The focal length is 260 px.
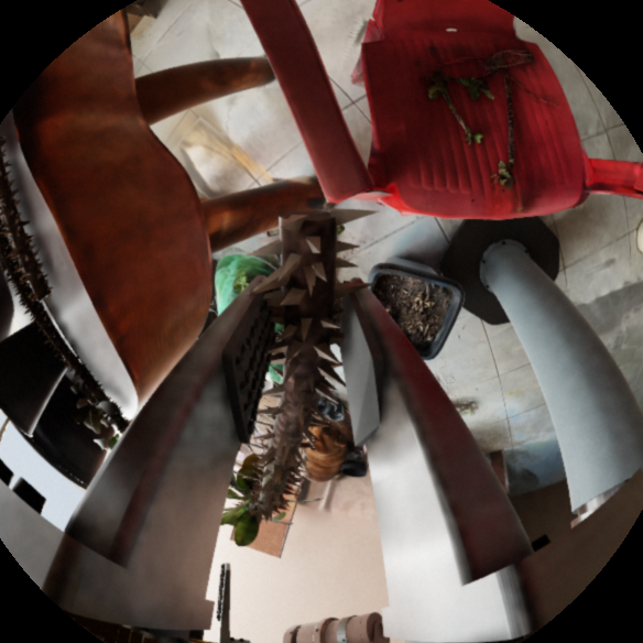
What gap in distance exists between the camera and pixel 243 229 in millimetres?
474

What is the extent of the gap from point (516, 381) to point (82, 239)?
1524mm

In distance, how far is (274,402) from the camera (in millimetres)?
1617

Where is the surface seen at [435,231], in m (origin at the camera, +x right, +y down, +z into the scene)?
(0.384, -0.304, 0.779)

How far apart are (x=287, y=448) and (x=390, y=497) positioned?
0.084 m

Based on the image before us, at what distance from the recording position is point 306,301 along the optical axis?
67 millimetres

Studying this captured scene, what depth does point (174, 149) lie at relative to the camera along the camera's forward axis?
2.516 ft

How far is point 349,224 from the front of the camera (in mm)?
837

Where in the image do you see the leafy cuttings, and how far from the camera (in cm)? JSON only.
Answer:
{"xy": [442, 82], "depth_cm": 25.8}

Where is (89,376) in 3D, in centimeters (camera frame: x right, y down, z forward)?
(-25.8, 5.8, 20.1)

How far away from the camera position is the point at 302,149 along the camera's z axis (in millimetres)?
714

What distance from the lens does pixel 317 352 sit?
77mm

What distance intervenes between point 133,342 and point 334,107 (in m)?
0.286

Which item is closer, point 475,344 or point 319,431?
point 475,344

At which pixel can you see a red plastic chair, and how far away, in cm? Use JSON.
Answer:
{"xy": [414, 178], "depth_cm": 37.1}

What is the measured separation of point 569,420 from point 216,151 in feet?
4.013

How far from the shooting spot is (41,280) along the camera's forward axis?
0.112 metres

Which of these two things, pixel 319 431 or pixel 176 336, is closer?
pixel 176 336

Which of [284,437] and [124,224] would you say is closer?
[284,437]

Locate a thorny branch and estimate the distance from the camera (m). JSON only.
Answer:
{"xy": [298, 298], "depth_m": 0.064}
